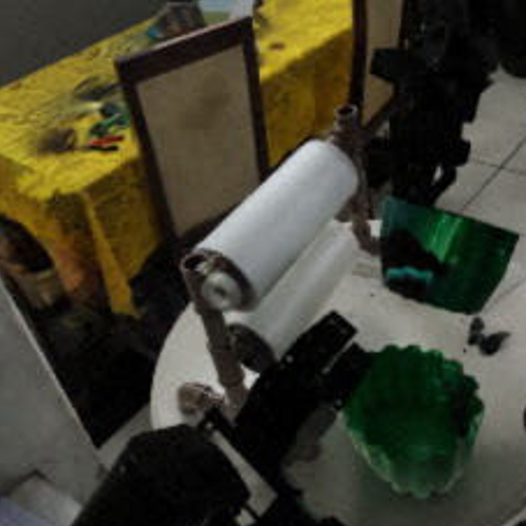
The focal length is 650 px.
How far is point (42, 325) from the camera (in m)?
1.838
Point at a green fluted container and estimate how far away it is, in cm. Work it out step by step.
Pixel: (397, 427)
Opposite edges: (384, 481), (442, 357)
Apparent size = √((442 − 384)² + (481 − 357)²) = 137 px
True size ≈ 15.7 cm
Depth = focal length × true size / apparent size = 650 × 15.7 / 137 = 74.5 cm
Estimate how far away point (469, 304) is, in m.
0.705
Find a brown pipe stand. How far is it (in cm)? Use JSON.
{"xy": [221, 339], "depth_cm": 73.3}
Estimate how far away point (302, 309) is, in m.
0.826
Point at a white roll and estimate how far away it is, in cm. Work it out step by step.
Pixel: (263, 253)
Opposite edges: (251, 194), (305, 248)
Apparent size = √((305 − 251)² + (248 − 194)²) = 76 px
True size ≈ 9.4 cm
Depth = focal length × true size / apparent size = 650 × 9.4 / 76 = 80.4 cm
